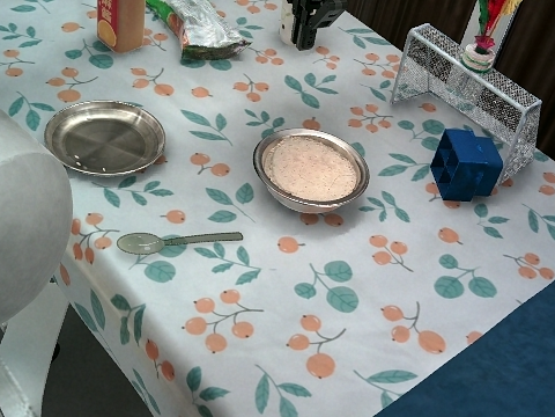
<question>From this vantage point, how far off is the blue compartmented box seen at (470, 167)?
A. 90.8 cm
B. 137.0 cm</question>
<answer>A. 90.8 cm</answer>
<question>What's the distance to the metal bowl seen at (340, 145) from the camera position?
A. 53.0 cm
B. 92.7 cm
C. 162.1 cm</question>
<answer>B. 92.7 cm</answer>
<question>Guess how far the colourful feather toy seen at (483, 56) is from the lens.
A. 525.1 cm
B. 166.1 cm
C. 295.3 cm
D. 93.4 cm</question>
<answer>D. 93.4 cm</answer>
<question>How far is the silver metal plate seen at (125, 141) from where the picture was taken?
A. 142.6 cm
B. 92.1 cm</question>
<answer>B. 92.1 cm</answer>
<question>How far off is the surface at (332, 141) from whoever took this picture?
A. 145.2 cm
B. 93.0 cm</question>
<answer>B. 93.0 cm</answer>
